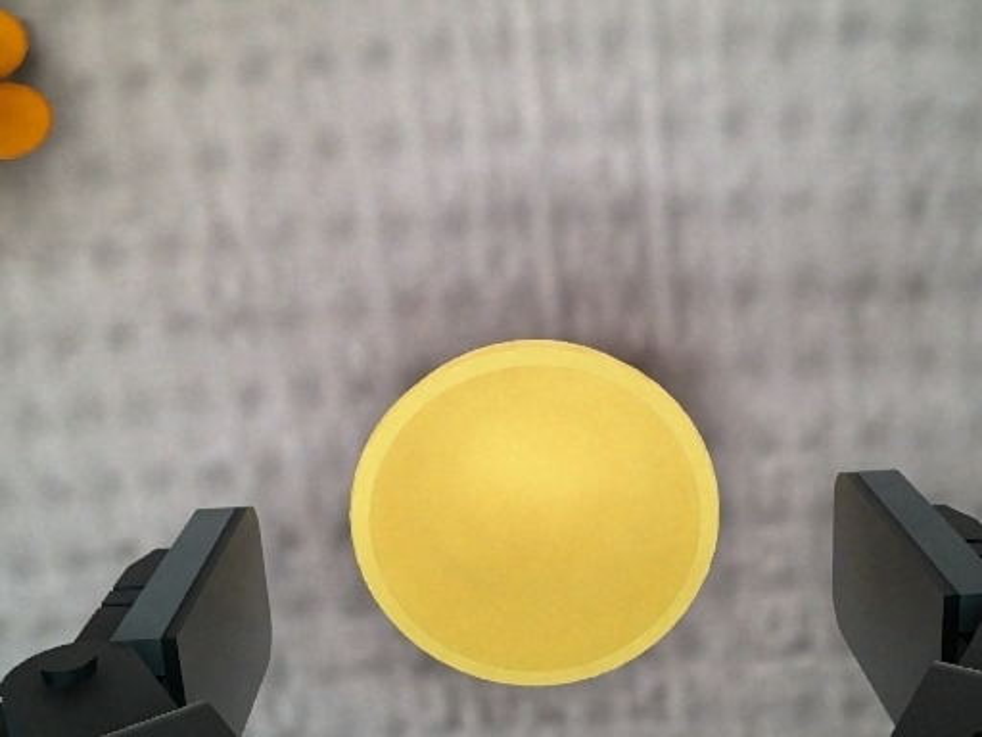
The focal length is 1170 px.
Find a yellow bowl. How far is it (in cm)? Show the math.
Position in the image: (490, 482)
Endpoints: (410, 639), (661, 387)
Apparent size = sqrt((661 - 410)^2 + (639 - 387)^2) = 356 px
True size ≈ 4.9 cm
Distance from the camera = focal length * true size / apparent size = 1170 * 4.9 / 356 = 16.1 cm
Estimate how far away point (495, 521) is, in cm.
17.5
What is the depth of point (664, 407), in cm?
15.1
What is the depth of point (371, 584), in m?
0.158
